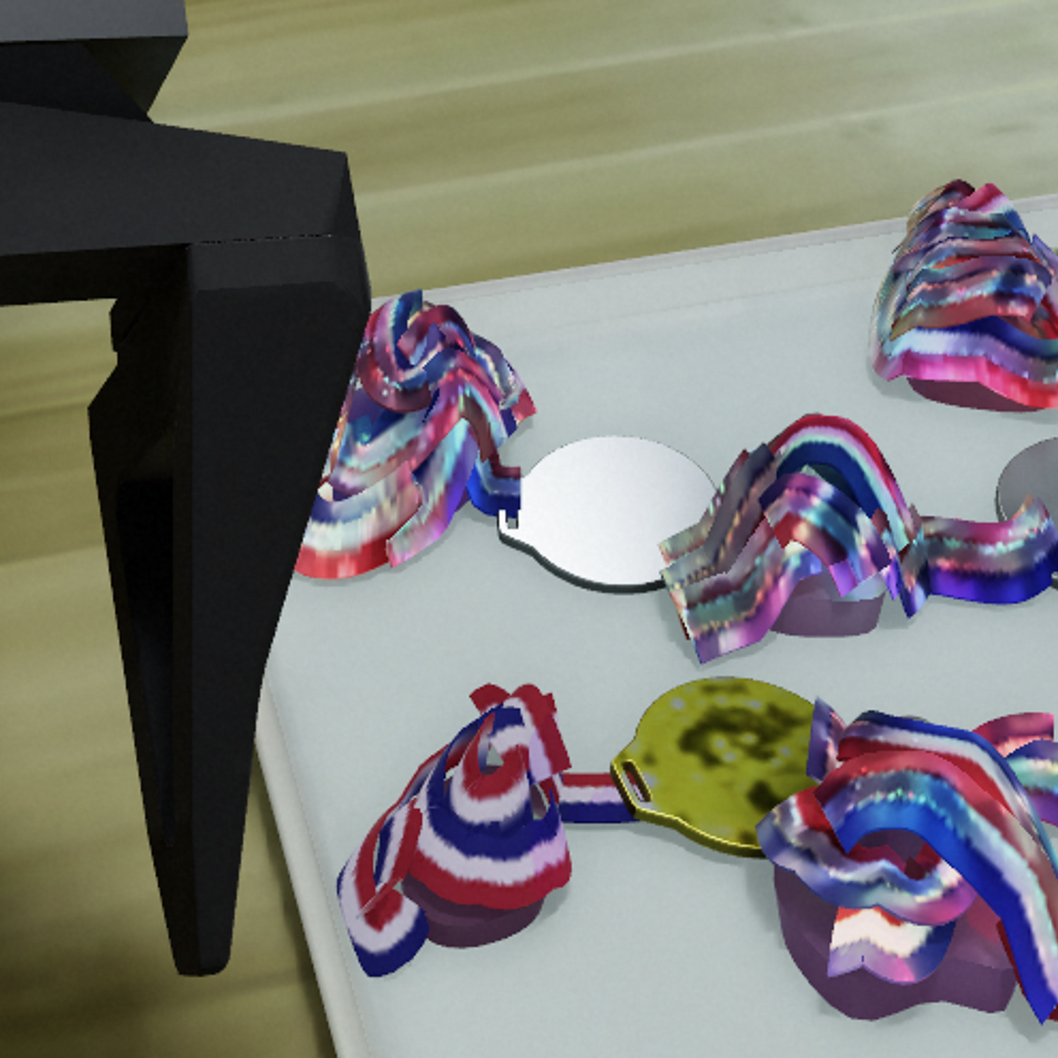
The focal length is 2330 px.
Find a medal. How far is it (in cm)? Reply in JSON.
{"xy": [896, 813], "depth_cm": 36.7}
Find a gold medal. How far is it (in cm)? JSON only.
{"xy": [730, 775], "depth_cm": 40.2}
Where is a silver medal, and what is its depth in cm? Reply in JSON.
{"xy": [786, 538], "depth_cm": 42.3}
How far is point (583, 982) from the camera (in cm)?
37.9
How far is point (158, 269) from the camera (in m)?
0.245
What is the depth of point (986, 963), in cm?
37.1
